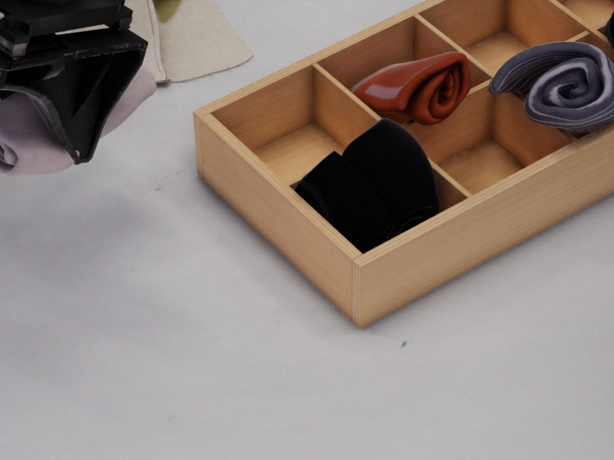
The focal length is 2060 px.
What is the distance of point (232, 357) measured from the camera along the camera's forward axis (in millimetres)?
1090

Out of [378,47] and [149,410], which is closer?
[149,410]

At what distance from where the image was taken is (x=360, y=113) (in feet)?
3.83

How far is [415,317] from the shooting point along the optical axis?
1.11 metres

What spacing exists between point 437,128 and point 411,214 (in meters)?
0.09

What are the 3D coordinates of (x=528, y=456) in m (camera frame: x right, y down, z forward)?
(0.112, 0.114, 1.037)

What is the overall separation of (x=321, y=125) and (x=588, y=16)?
201 millimetres

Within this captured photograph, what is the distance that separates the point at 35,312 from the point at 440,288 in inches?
8.69

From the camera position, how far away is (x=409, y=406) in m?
1.06

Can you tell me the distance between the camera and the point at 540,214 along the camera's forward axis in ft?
3.76

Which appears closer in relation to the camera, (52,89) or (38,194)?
(52,89)

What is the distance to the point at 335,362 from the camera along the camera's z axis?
1.09m

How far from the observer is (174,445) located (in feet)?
3.43

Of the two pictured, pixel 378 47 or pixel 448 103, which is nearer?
pixel 448 103

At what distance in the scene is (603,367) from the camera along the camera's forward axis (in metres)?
1.08

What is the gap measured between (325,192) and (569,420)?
0.17 meters

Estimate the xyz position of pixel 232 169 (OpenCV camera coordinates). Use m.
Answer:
(-0.042, -0.034, 1.152)

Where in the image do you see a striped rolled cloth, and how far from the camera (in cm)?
(550, 83), 112.2 cm

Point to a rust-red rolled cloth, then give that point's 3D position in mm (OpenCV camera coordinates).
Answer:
(422, 82), at (64, -82, 1146)
